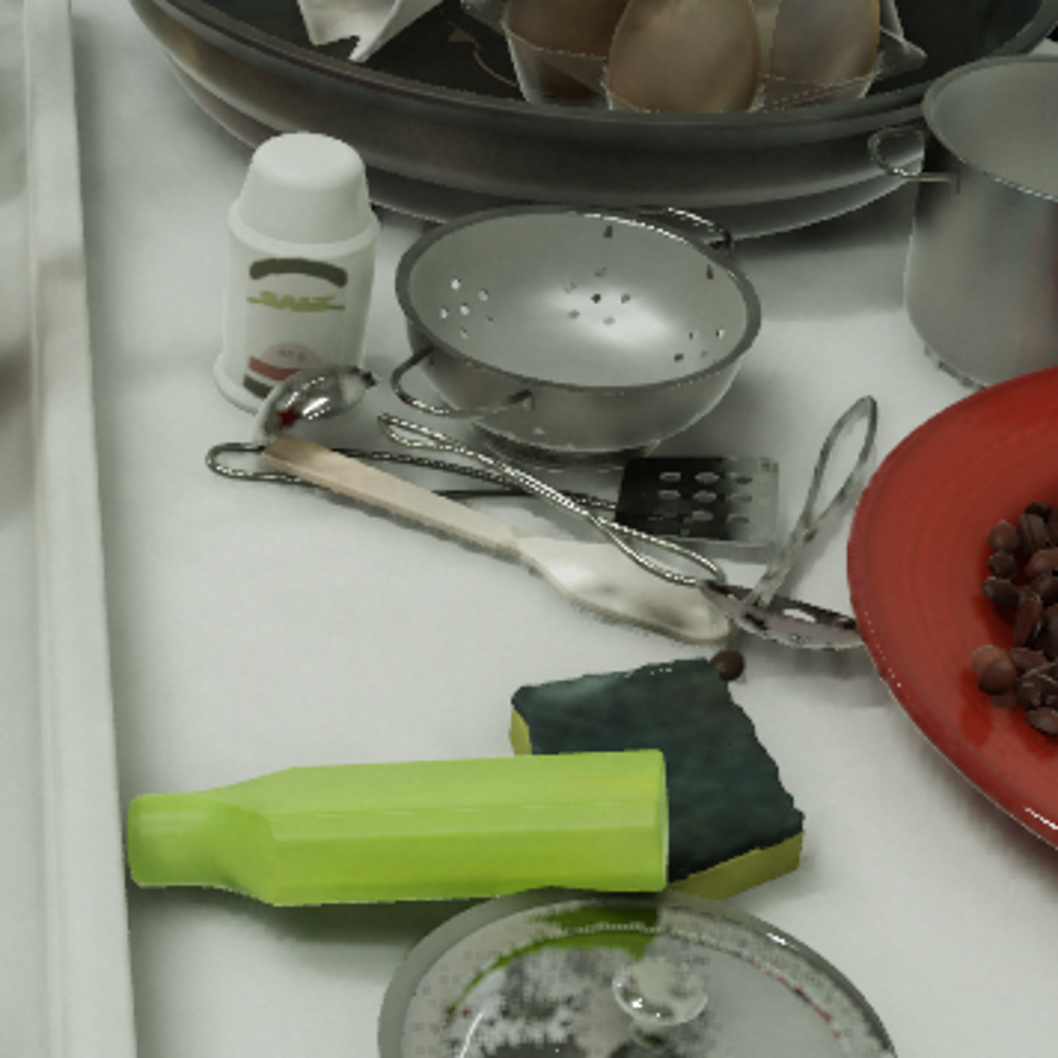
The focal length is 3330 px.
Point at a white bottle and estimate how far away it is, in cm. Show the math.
Position in the image: (274, 313)
Opposite edges: (223, 300), (368, 314)
Apparent size = √((368 - 223)² + (314 - 300)²) = 146 px
Actual size ≈ 3.8 cm
Distance = focal length · actual size / apparent size = 3330 · 3.8 / 146 = 86.7 cm
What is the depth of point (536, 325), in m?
0.91
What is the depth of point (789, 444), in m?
0.89
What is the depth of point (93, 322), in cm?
92.2
